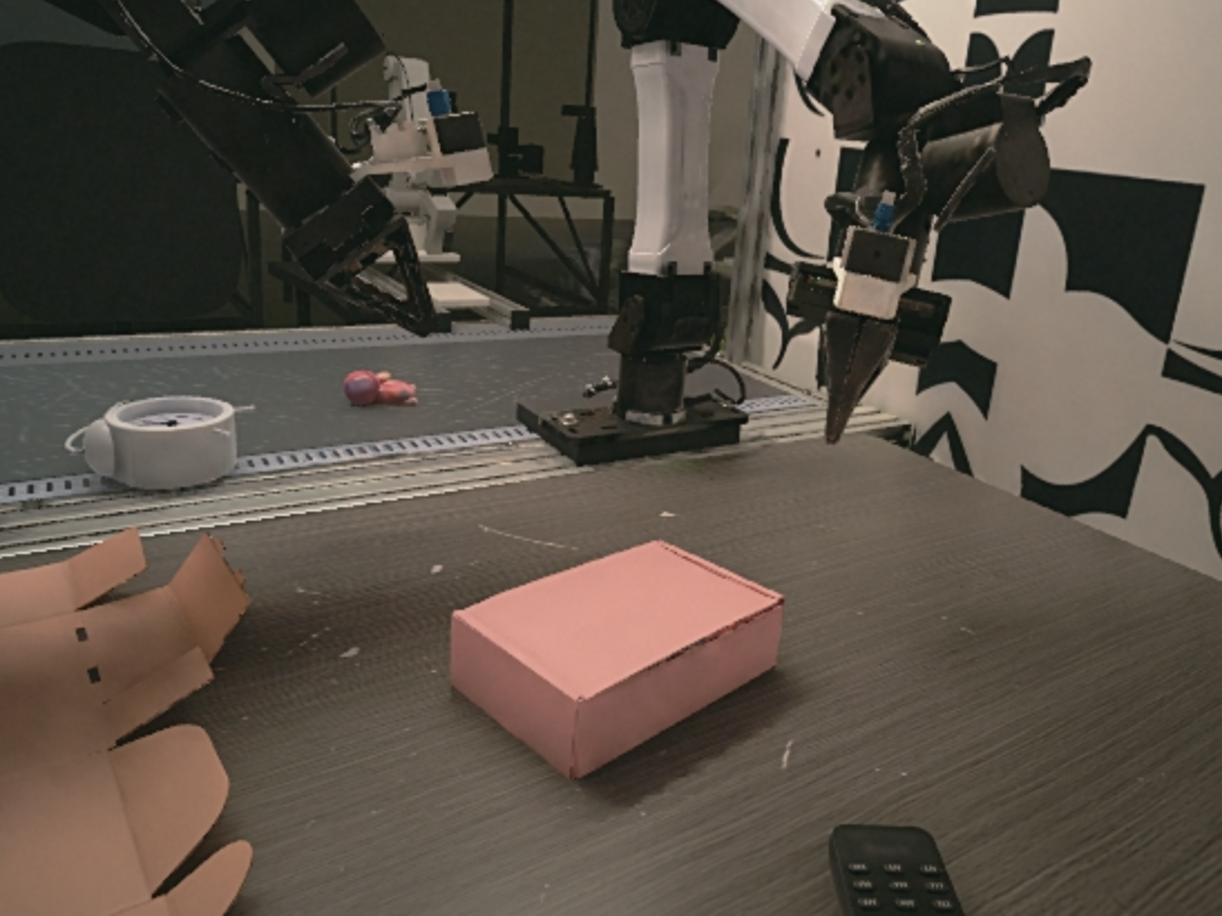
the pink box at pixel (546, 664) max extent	171mm.
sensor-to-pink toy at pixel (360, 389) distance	902mm.
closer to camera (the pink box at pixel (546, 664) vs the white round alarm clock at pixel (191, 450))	The pink box.
